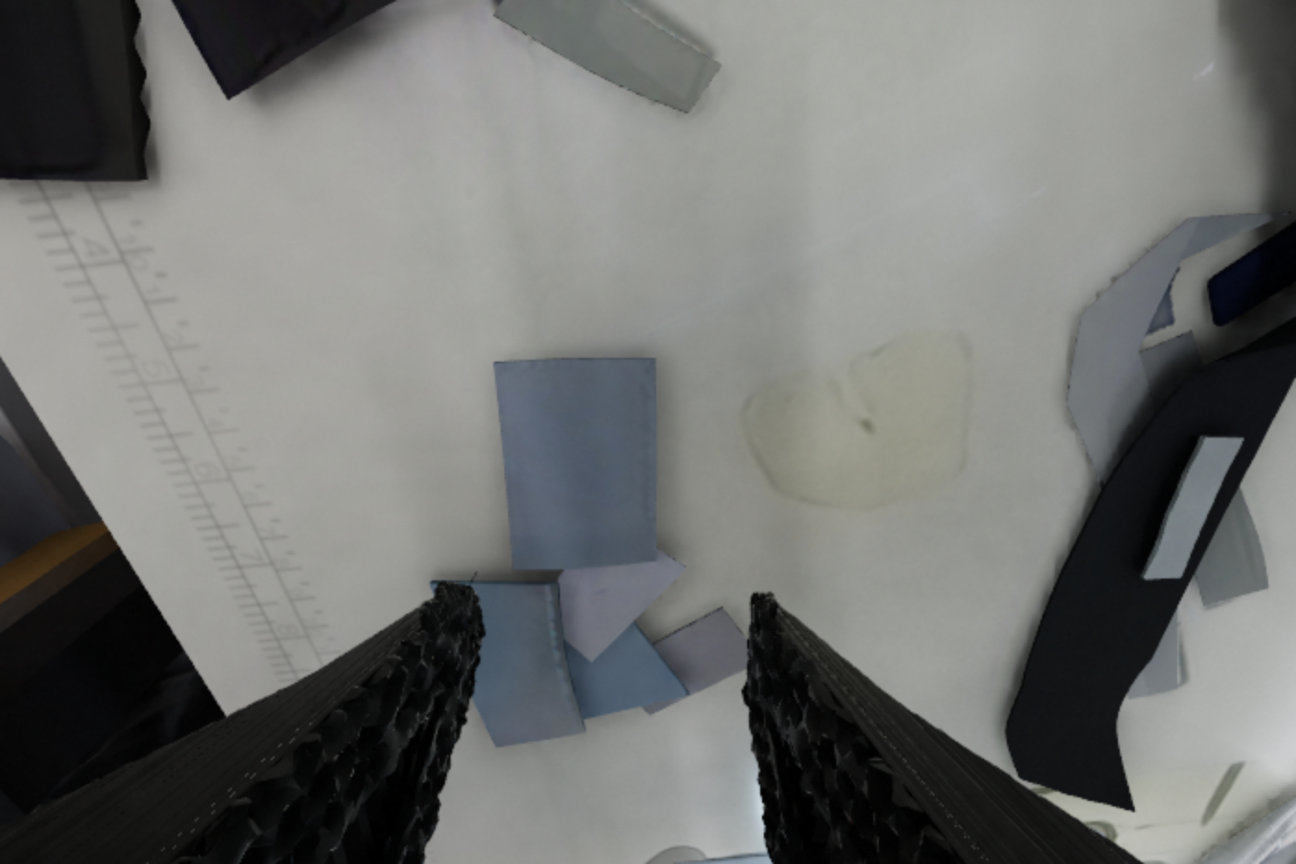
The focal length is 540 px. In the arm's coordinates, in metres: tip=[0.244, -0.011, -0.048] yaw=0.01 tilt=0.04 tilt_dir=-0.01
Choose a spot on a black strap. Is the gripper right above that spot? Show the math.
Black strap: at (1146, 501)
Where the gripper would land: (613, 499)
Gap right in the image ≈ 0.136 m
Gap up in the image ≈ 0.004 m
Image right, in the arm's axes = (cos(yaw), sin(yaw)) = (cos(0.01), sin(0.01)) = (1.000, 0.010)
Image up, in the arm's axes = (-sin(yaw), cos(yaw)) = (-0.010, 1.000)
Move = gap right * image right + gap up * image up = 0.136 * (1.000, 0.010) + 0.004 * (-0.010, 1.000) = (0.136, 0.005) m
New position = tip + move = (0.244, -0.011) + (0.136, 0.005) = (0.380, -0.006) m
Distance to move = sqrt(0.136^2 + 0.005^2) = 0.136 m
Lined up (within 0.02 m)? 0.136 >= 0.02, so no
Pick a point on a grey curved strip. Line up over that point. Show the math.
Grey curved strip: at (1126, 392)
Where the gripper would land: (613, 499)
Gap right in the image ≈ 0.120 m
Gap up in the image ≈ 0.032 m
Image right, in the arm's axes = (cos(yaw), sin(yaw)) = (cos(0.01), sin(0.01)) = (1.000, 0.010)
Image up, in the arm's axes = (-sin(yaw), cos(yaw)) = (-0.010, 1.000)
Move = gap right * image right + gap up * image up = 0.120 * (1.000, 0.010) + 0.032 * (-0.010, 1.000) = (0.120, 0.033) m
New position = tip + move = (0.244, -0.011) + (0.120, 0.033) = (0.364, 0.022) m
Distance to move = sqrt(0.120^2 + 0.033^2) = 0.124 m
Lined up before moving (within 0.02 m)? 0.124 >= 0.02, so no
